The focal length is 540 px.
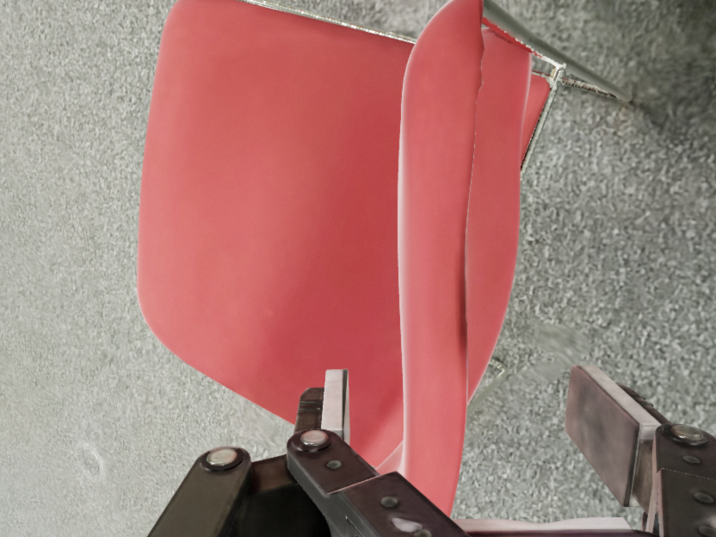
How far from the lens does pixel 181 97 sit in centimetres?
60.4

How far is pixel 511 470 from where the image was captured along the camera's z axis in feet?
3.32

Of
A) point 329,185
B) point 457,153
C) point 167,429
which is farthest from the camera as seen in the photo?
point 167,429

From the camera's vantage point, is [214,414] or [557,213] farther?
[214,414]

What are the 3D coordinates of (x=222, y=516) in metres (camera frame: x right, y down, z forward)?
(-0.023, 0.042, 0.091)

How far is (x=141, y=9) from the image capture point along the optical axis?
120.0 cm

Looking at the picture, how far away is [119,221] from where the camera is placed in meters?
1.39

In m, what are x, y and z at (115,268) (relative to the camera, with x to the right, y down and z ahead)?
(-0.645, -0.001, 1.435)

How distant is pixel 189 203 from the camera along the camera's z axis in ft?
2.10

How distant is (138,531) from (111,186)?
1079mm

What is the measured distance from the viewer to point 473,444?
1039 mm

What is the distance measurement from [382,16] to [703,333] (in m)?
0.72

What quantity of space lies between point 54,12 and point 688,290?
4.869 feet

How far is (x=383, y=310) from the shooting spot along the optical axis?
1.891 feet

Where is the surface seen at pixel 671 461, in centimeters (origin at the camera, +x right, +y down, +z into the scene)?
(6.1, 3.8, 10.5)

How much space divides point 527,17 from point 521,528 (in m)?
0.89

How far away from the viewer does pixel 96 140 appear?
136.1cm

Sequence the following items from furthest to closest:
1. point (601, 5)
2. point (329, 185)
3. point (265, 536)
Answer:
1. point (601, 5)
2. point (329, 185)
3. point (265, 536)

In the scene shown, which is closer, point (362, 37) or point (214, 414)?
point (362, 37)

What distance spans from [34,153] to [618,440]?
1.70 metres

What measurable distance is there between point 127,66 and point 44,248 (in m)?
0.64

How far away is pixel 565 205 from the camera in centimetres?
87.2

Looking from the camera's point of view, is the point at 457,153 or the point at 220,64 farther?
the point at 220,64
